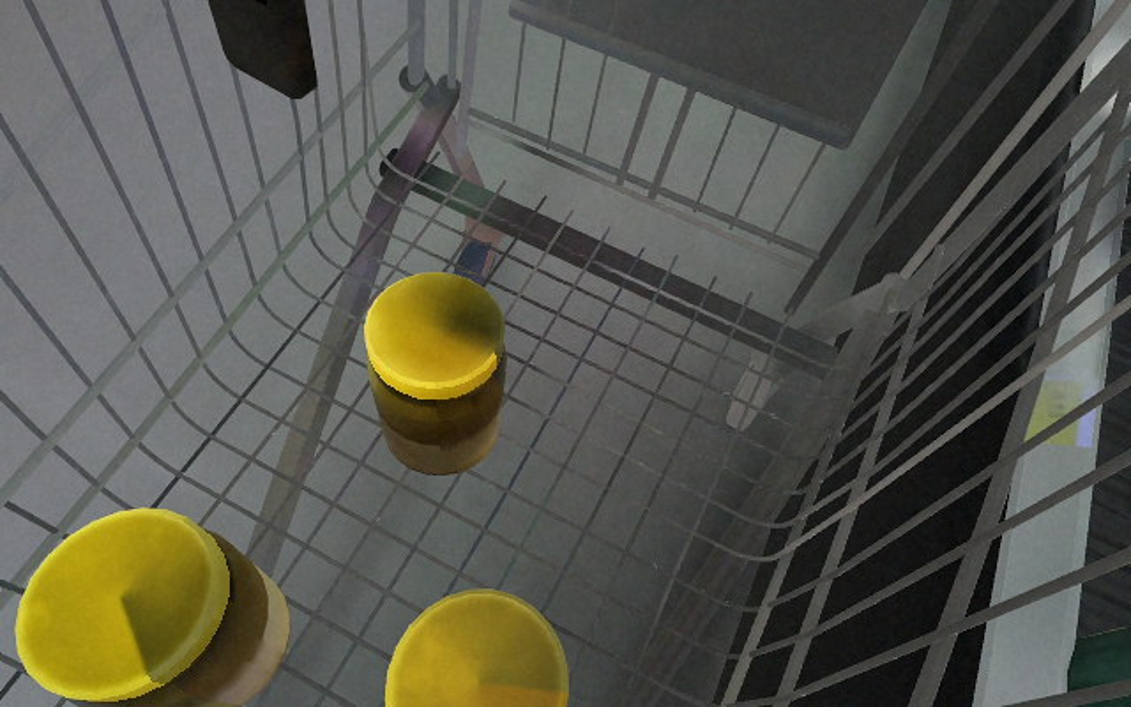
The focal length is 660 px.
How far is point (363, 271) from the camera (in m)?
0.49
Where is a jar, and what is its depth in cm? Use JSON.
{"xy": [423, 327], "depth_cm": 30.1}
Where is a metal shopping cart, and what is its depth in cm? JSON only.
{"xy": [785, 50], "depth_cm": 37.0}
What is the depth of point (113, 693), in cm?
21.5
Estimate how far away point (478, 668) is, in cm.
23.2
